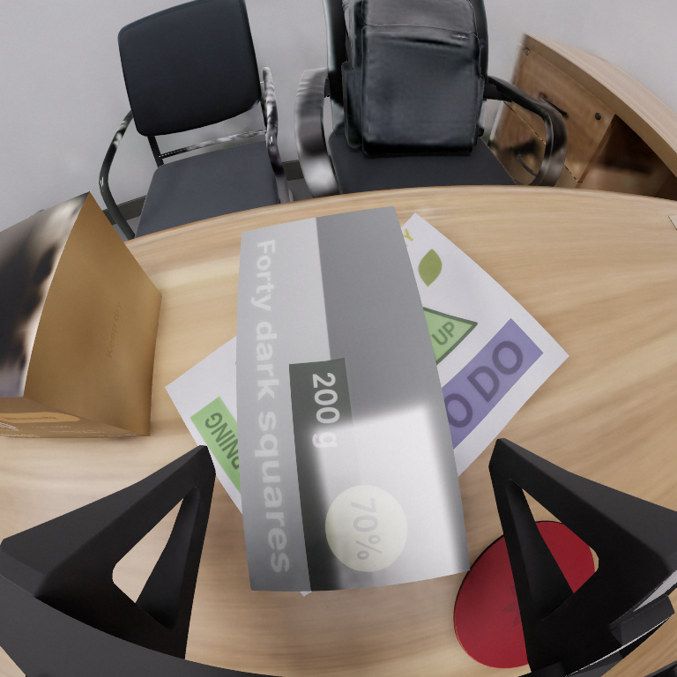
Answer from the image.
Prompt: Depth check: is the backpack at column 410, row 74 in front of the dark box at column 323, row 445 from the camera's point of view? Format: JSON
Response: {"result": false}

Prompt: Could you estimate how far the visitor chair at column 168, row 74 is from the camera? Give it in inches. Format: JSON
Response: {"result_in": 26.3}

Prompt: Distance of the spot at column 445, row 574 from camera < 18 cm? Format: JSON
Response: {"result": true}

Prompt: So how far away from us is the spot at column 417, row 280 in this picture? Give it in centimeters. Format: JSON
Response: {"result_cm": 20.3}

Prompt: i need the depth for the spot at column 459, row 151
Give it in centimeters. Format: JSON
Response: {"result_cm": 75.7}

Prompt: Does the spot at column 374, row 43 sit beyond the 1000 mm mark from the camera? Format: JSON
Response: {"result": false}

